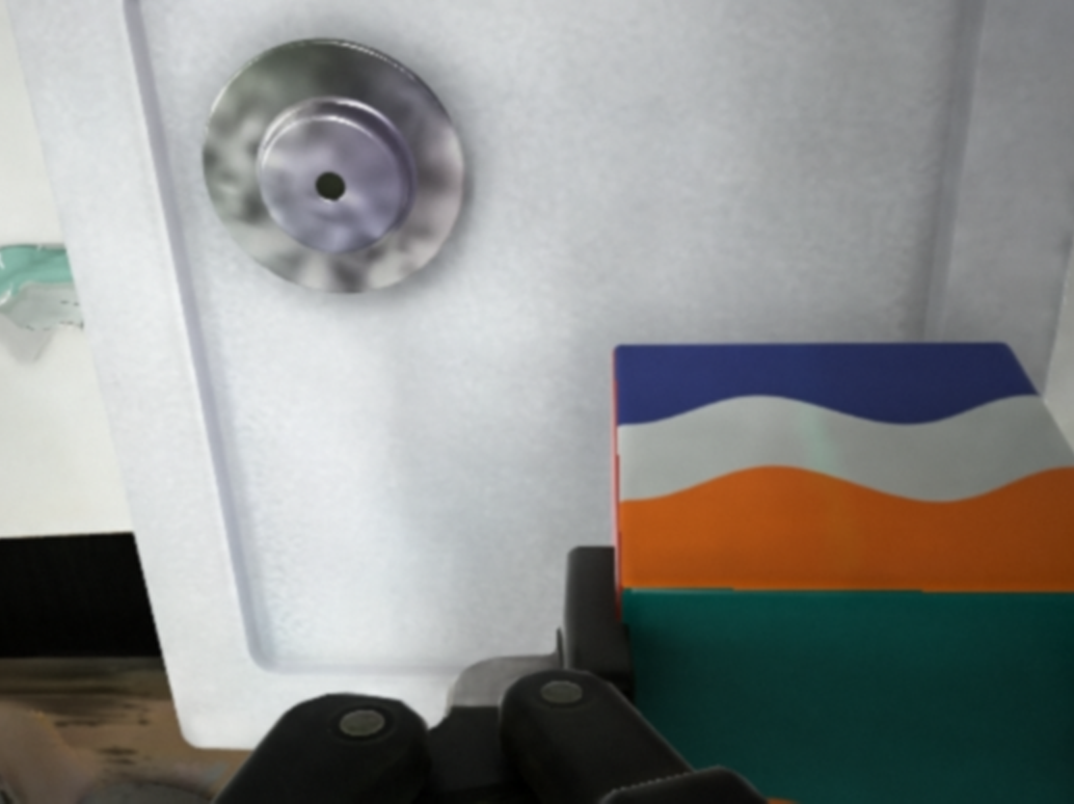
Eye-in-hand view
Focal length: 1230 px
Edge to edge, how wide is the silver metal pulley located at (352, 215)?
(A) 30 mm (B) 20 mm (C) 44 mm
C

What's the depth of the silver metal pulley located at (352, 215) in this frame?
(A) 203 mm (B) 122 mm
A

